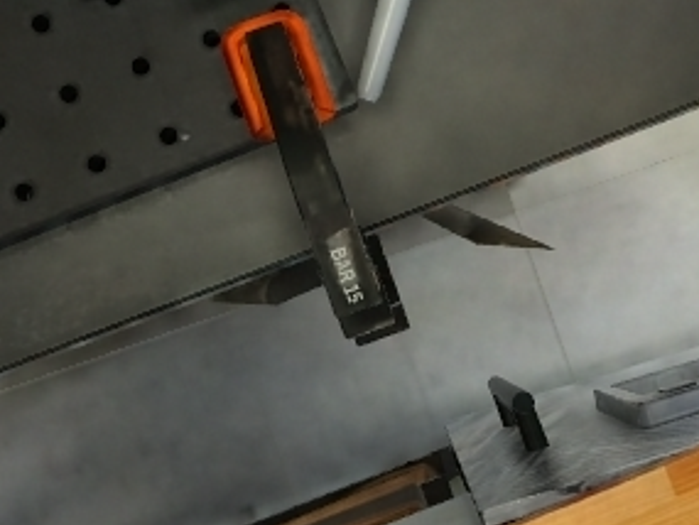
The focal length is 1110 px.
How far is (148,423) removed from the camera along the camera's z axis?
1.115 meters

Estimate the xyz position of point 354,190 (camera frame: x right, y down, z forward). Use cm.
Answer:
(0.2, -2.5, 38.9)

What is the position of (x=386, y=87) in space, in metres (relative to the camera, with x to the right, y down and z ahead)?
(0.014, -0.062, 0.390)

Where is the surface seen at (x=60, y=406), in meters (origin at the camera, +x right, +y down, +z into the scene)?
(-0.279, 0.140, 1.120)

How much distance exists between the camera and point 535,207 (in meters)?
1.107

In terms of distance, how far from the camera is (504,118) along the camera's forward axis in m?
0.388

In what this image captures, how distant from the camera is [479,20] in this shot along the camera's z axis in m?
0.390

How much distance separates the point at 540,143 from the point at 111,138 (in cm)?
14.6

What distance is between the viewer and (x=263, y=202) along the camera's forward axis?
390 mm

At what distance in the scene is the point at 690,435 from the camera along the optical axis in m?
0.569

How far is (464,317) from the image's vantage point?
1105 millimetres

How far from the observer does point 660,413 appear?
631 millimetres

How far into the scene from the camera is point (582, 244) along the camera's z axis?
3.619 feet
